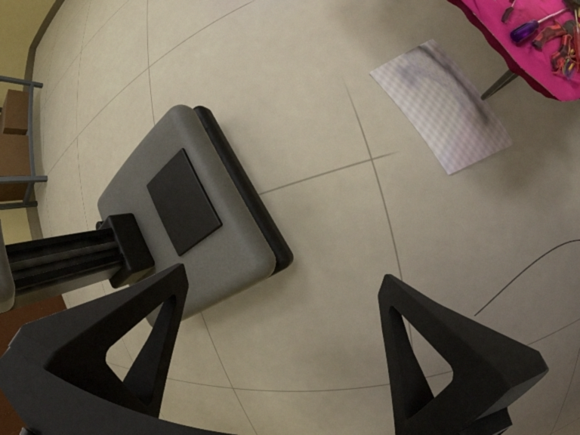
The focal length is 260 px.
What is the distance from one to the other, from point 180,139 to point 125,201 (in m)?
0.256

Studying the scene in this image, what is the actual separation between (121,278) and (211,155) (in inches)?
14.64

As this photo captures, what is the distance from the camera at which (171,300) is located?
97 mm

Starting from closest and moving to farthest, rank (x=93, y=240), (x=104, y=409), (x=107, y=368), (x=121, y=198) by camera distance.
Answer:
(x=104, y=409) → (x=107, y=368) → (x=93, y=240) → (x=121, y=198)

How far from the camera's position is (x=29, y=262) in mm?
294

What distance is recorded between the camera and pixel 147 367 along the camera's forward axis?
7.8 cm

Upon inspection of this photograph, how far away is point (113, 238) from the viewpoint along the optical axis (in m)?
0.519

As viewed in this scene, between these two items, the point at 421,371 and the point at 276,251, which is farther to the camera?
the point at 276,251

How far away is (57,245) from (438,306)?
60.2cm

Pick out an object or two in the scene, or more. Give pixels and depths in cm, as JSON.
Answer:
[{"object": "purple screwdriver", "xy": [514, 34], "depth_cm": 19.7}]

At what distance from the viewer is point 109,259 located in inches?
18.49

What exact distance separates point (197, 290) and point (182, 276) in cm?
49.5

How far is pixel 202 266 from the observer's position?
0.537 m

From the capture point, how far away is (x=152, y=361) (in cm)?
8.0

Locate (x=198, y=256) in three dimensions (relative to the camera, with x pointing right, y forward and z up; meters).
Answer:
(-0.201, 0.539, -0.085)

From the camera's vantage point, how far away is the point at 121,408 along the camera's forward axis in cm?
2.9

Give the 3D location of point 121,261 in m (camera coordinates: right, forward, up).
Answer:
(-0.395, 0.513, -0.104)

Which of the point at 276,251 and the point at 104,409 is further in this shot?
the point at 276,251
